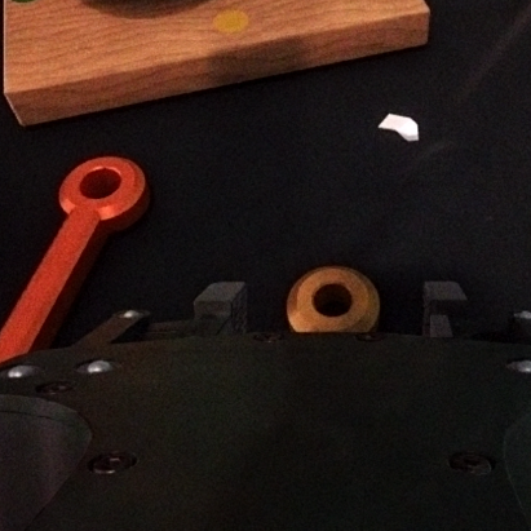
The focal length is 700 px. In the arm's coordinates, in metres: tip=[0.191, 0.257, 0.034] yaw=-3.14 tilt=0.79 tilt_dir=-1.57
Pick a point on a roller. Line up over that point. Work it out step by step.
Roller: at (326, 281)
Spot straight below the gripper: (337, 377)
Offset right in the picture ≈ -0.004 m
Offset up in the picture ≈ 0.024 m
Picture right, in the arm's axes = (cos(yaw), sin(yaw)) = (cos(-3.14), sin(-3.14)) = (-1.000, -0.002)
Picture up, in the arm's axes = (-sin(yaw), cos(yaw)) = (0.002, -1.000)
Move = offset right · picture right + offset up · picture up = -0.004 · (-1.000, -0.002) + 0.024 · (0.002, -1.000) = (0.004, -0.024) m
New position = tip + move = (0.191, 0.257) + (0.004, -0.024) = (0.195, 0.233) m
Length of the move = √(0.004² + (-0.024)²) = 0.024 m
Lined up before the move (within 0.02 m)? 0.024 ≥ 0.02, so no
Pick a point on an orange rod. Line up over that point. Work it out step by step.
Orange rod: at (70, 244)
Spot straight below the gripper: (337, 377)
Offset right in the picture ≈ -0.078 m
Offset up in the picture ≈ 0.036 m
Picture right, in the arm's axes = (cos(yaw), sin(yaw)) = (cos(-3.14), sin(-3.14)) = (-1.000, -0.002)
Picture up, in the arm's axes = (-sin(yaw), cos(yaw)) = (0.002, -1.000)
Move = offset right · picture right + offset up · picture up = -0.078 · (-1.000, -0.002) + 0.036 · (0.002, -1.000) = (0.078, -0.036) m
New position = tip + move = (0.191, 0.257) + (0.078, -0.036) = (0.269, 0.221) m
Length of the move = √(0.078² + (-0.036)²) = 0.086 m
Lined up before the move (within 0.02 m)? 0.086 ≥ 0.02, so no
